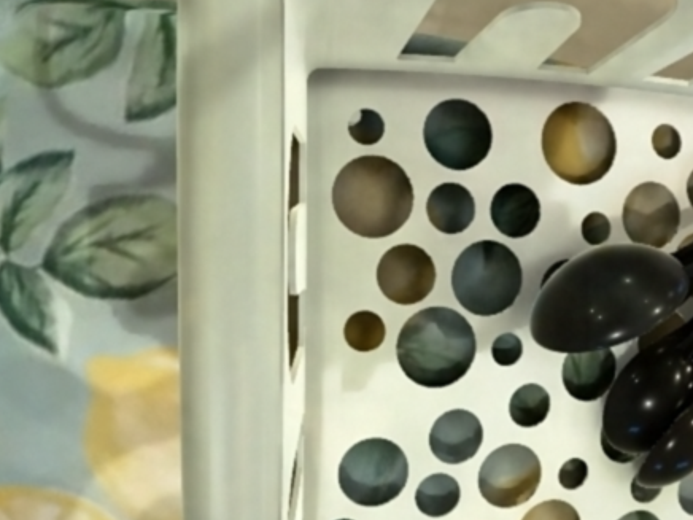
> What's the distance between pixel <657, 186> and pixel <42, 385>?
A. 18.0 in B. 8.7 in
B
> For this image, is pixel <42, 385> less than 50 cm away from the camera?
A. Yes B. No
A
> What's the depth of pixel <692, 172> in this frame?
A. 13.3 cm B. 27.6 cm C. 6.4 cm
B
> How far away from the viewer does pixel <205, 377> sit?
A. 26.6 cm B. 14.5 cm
B
